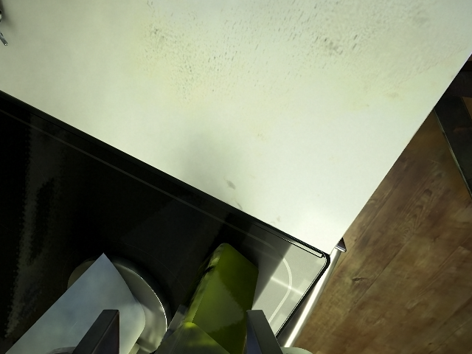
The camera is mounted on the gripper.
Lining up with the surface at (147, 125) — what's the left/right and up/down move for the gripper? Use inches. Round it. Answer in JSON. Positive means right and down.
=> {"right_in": -2, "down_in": -5}
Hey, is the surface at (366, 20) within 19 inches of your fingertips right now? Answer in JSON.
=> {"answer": true}
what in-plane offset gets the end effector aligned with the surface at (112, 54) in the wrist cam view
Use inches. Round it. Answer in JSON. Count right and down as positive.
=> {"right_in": -4, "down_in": -8}
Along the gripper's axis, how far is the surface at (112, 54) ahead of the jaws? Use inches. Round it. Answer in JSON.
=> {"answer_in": 7}
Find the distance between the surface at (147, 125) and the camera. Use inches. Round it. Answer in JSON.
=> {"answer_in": 13}
